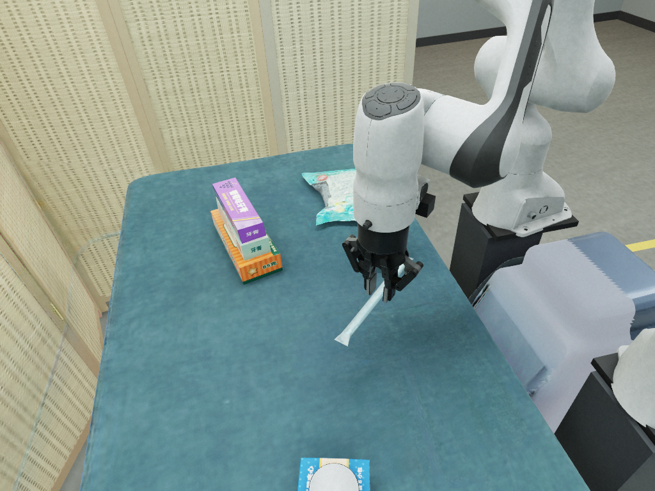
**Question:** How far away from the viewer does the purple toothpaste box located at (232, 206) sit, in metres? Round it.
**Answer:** 0.9 m

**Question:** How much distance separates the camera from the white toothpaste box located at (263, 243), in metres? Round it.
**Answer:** 0.9 m

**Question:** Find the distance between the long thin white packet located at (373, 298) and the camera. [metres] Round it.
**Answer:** 0.7 m

